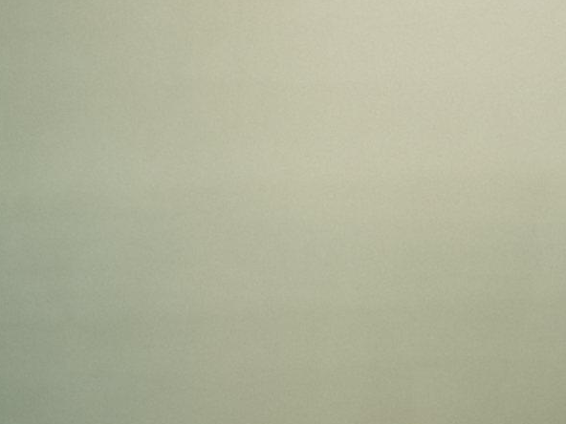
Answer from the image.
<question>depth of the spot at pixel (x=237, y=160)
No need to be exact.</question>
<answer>Measured from the camera, the spot at pixel (x=237, y=160) is 2 centimeters away.</answer>
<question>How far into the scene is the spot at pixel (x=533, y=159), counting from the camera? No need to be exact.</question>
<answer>The z-distance from the camera to the spot at pixel (x=533, y=159) is 2 centimeters.</answer>
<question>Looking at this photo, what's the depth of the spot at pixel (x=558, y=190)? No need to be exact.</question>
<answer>The spot at pixel (x=558, y=190) lies at roughly 2 centimeters from the camera.</answer>
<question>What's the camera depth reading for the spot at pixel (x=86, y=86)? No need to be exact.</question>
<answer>Seen from the camera, the spot at pixel (x=86, y=86) lies at a depth of 2 centimeters.</answer>
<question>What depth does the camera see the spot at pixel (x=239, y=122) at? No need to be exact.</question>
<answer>The spot at pixel (x=239, y=122) sits 2 centimeters from the camera.</answer>
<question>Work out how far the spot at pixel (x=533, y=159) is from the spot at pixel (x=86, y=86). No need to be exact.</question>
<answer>Measured in 3D, the distance from the spot at pixel (x=533, y=159) to the spot at pixel (x=86, y=86) is 1 centimeter.</answer>
